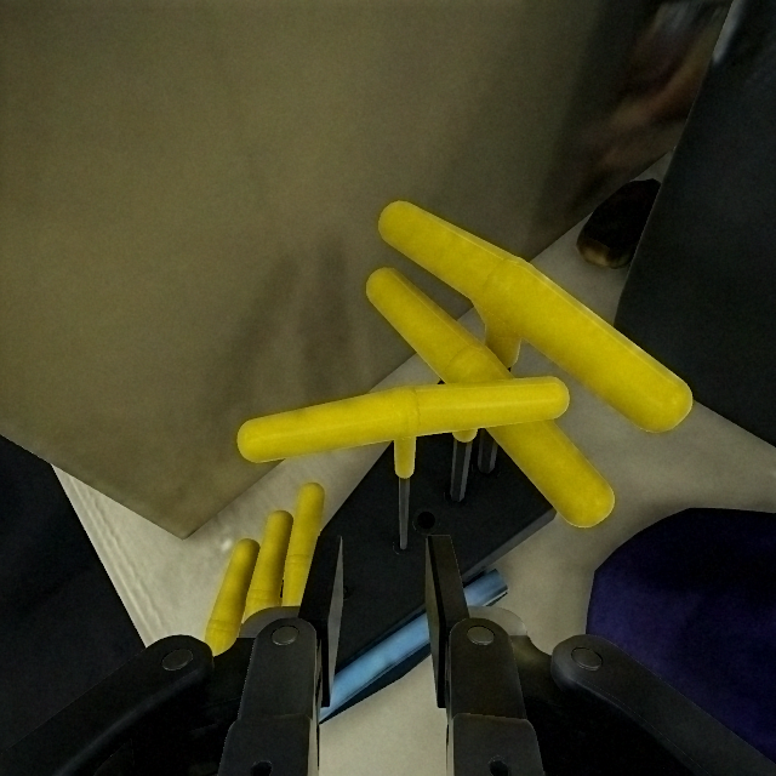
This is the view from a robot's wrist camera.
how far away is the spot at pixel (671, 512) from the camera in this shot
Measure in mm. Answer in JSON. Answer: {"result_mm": 316}
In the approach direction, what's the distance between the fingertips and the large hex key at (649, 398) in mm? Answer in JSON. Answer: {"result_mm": 5}
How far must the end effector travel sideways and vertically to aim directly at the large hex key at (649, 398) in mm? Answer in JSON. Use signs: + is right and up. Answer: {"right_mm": 74, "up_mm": 49}
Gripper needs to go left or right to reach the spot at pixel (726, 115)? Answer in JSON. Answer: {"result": "right"}
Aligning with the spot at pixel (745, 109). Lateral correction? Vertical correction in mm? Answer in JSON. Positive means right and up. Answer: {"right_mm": 180, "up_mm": 166}
